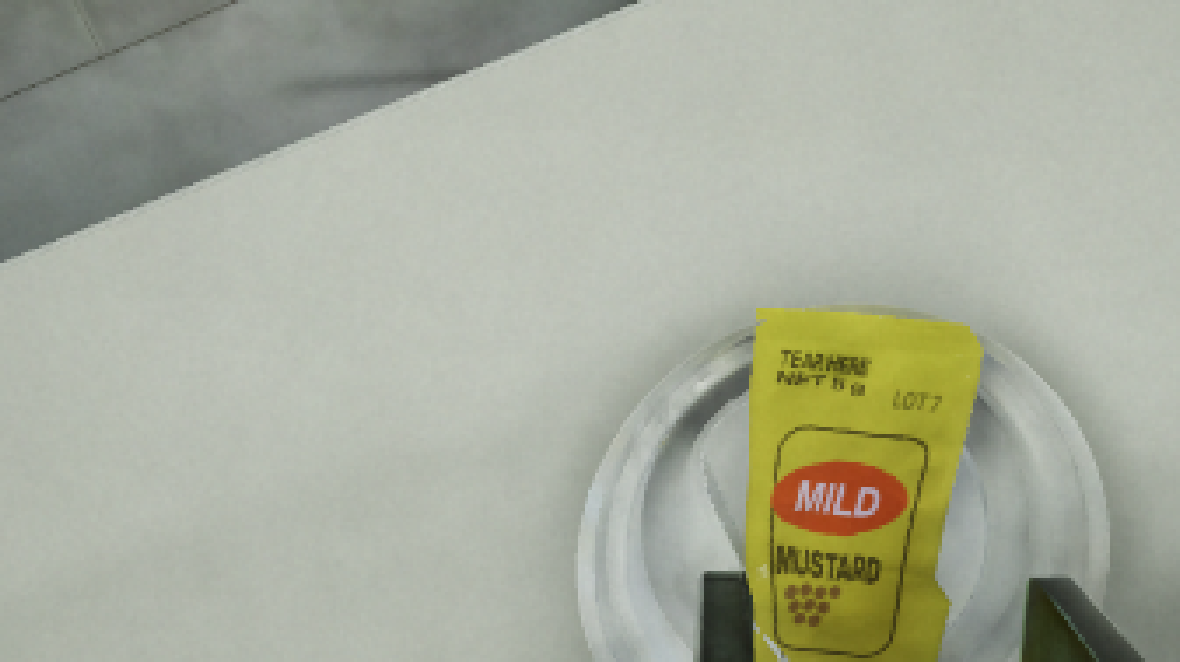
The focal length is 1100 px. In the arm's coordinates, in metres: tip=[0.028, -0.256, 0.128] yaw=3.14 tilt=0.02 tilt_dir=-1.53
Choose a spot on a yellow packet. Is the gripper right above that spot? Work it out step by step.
Yellow packet: at (821, 390)
Where the gripper would land: (856, 552)
Gap right in the image ~ -0.009 m
Gap up in the image ~ 0.032 m
Image right, in the arm's axes = (cos(yaw), sin(yaw)) = (cos(3.14), sin(3.14)) = (-1.000, 0.002)
Image up, in the arm's axes = (-sin(yaw), cos(yaw)) = (-0.002, -1.000)
Move = gap right * image right + gap up * image up = -0.009 * (-1.000, 0.002) + 0.032 * (-0.002, -1.000) = (0.009, -0.032) m
New position = tip + move = (0.028, -0.256) + (0.009, -0.032) = (0.037, -0.288) m
Length of the move = sqrt(0.009**2 + (-0.032)**2) = 0.033 m
Lined up (within 0.02 m)? 0.033 >= 0.02, so no
